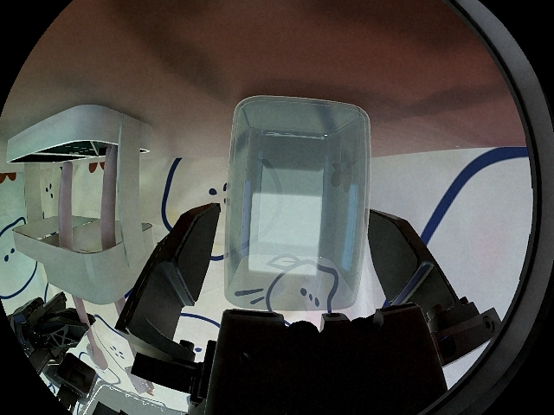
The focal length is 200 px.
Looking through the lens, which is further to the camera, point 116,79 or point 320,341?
point 116,79

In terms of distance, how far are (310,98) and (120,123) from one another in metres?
0.11

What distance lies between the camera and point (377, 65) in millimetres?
46

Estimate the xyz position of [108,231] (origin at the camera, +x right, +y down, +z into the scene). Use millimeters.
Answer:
(-101, 14, 91)

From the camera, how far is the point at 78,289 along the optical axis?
7.2cm

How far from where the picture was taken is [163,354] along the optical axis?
0.141 feet

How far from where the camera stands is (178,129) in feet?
0.47

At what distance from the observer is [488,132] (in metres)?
0.06

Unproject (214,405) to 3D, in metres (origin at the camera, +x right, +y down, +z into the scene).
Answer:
(-0.008, 0.024, 0.015)

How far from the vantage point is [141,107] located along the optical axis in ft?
0.27

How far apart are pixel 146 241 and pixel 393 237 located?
0.16m

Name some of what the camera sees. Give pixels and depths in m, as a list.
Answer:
- translucent cup [302, 248]: 0.084 m
- white toothbrush holder [64, 140]: 0.058 m

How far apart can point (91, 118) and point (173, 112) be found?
0.05 m

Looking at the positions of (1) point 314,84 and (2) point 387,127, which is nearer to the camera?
(1) point 314,84

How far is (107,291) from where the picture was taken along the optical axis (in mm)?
80

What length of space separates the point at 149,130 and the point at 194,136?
0.06 metres

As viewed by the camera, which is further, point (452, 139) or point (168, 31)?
point (452, 139)

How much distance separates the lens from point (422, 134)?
104mm
